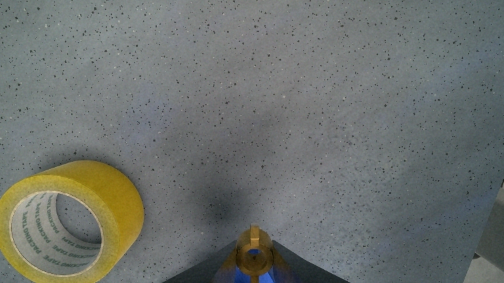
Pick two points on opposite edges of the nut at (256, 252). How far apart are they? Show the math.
Actual size ≈ 2.1 cm
Edge pixels: (236, 252), (272, 252)
Size in pixels = 272 - 236 = 36 px
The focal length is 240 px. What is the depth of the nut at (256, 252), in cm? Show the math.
Distance = focal length · actual size / size in pixels = 240 · 2.1 / 36 = 14.0 cm
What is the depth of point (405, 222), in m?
0.25
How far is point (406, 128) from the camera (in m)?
0.23
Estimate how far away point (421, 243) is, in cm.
24.9
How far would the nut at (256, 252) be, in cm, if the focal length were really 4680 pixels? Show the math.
Distance = focal length · actual size / size in pixels = 4680 · 2.1 / 36 = 273.0 cm
